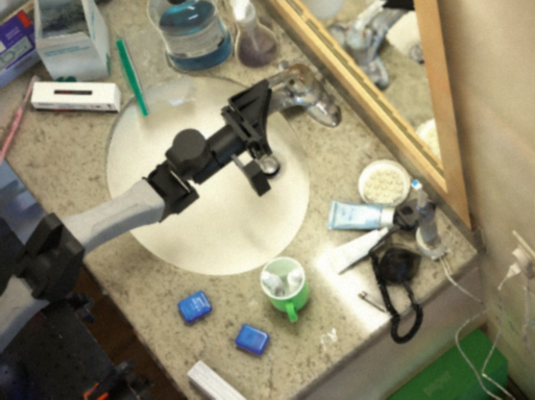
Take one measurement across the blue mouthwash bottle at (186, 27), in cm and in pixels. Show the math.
True size: about 11.0 cm
Opposite edges: (162, 38), (219, 14)
Size in pixels = sqrt((219 - 162)^2 + (38 - 14)^2) = 62 px
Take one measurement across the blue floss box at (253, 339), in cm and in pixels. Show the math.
True size: about 5.3 cm
Opposite edges: (238, 333), (266, 345)
Size in pixels = sqrt((266 - 238)^2 + (345 - 333)^2) = 30 px
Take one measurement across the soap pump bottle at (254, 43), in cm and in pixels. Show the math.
True size: about 7.9 cm
Opposite edges: (234, 51), (275, 36)
Size in pixels = sqrt((275 - 234)^2 + (51 - 36)^2) = 44 px
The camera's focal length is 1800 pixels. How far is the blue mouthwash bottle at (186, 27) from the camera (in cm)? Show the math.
Distance = focal length * true size / size in pixels = 1800 * 11.0 / 62 = 319.4 cm
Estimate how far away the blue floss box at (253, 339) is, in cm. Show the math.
Distance = focal length * true size / size in pixels = 1800 * 5.3 / 30 = 318.0 cm
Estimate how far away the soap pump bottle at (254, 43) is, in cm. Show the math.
Distance = focal length * true size / size in pixels = 1800 * 7.9 / 44 = 323.2 cm
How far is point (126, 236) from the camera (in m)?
3.210
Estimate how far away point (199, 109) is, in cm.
340.6
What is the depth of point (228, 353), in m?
3.104
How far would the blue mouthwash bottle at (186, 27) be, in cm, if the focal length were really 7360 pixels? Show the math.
Distance = focal length * true size / size in pixels = 7360 * 11.0 / 62 = 1305.8 cm
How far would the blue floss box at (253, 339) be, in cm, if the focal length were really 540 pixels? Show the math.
Distance = focal length * true size / size in pixels = 540 * 5.3 / 30 = 95.4 cm
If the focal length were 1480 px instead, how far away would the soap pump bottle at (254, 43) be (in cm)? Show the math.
Distance = focal length * true size / size in pixels = 1480 * 7.9 / 44 = 265.7 cm
